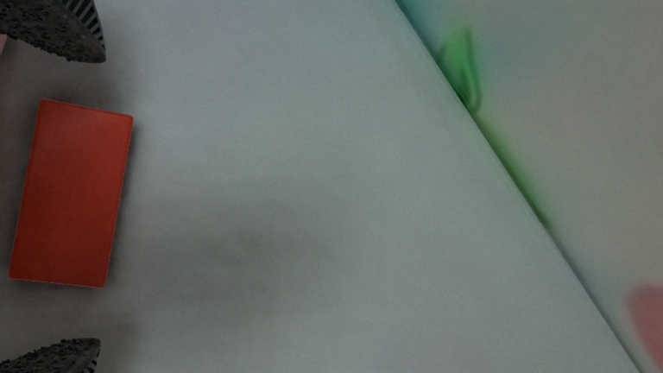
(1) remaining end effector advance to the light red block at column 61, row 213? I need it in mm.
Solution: 9 mm in the pointing direction.
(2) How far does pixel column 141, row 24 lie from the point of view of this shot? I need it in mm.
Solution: Depth: 239 mm.
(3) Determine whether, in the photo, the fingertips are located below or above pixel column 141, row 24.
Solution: In the photo, the fingertips are below pixel column 141, row 24.
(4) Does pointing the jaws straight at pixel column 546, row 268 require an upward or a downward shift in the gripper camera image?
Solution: It's down.
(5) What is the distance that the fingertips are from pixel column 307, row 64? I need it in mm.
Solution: My estimate: 100 mm.
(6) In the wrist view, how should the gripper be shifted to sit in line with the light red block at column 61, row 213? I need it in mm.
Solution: 22 mm left and 4 mm down in the gripper's own frame.
